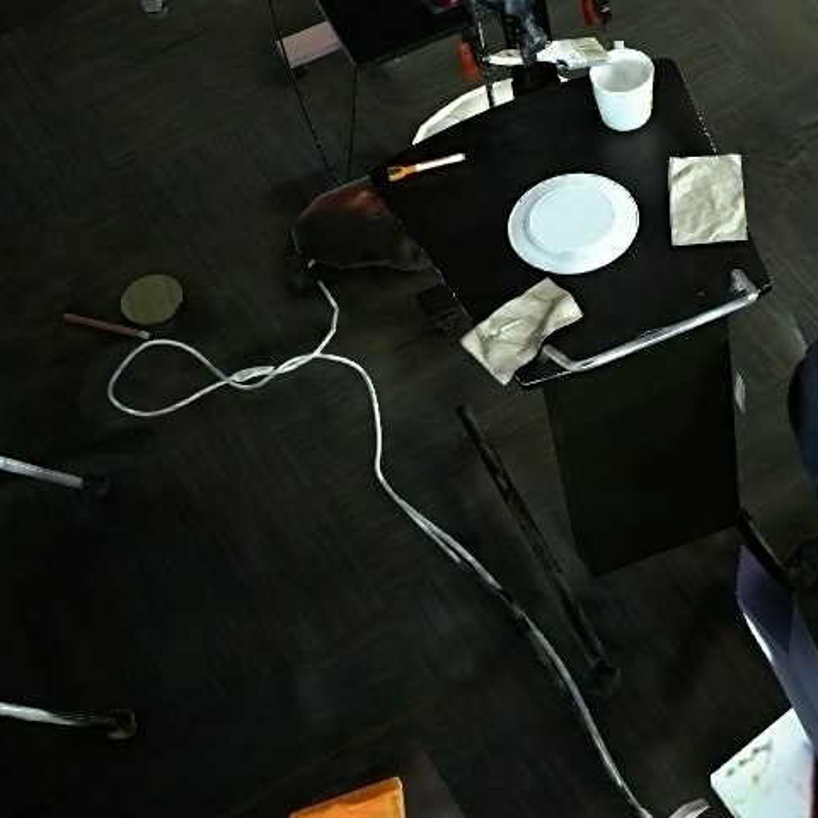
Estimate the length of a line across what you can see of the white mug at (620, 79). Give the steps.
Actual span ≈ 13.5 cm
Edge pixels: (618, 130), (623, 40)
Apparent span = √((623 - 618)² + (130 - 40)²) = 90 px
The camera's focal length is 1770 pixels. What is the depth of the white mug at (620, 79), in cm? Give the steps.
Depth = focal length × actual span / apparent span = 1770 × 13.5 / 90 = 265.5 cm
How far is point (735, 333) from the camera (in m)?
3.28
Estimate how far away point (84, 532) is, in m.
3.21
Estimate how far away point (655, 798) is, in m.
2.78
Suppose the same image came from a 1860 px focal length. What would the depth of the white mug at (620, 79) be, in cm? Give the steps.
Depth = focal length × actual span / apparent span = 1860 × 13.5 / 90 = 279.0 cm
